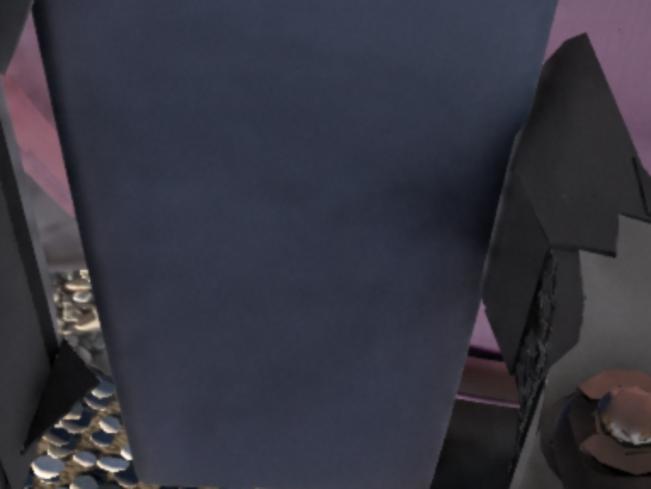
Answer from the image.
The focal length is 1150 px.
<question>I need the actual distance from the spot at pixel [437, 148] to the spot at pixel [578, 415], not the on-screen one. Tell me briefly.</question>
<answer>The distance is about 0.040 metres.</answer>
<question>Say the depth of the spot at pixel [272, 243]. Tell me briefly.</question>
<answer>It's roughly 0.130 metres from the lens.</answer>
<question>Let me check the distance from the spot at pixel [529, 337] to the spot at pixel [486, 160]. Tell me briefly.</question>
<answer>About 0.019 metres.</answer>
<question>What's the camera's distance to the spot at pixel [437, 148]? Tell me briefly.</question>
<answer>0.118 metres from the camera.</answer>
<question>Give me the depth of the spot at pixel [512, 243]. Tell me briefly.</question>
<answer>Estimated at 0.114 metres.</answer>
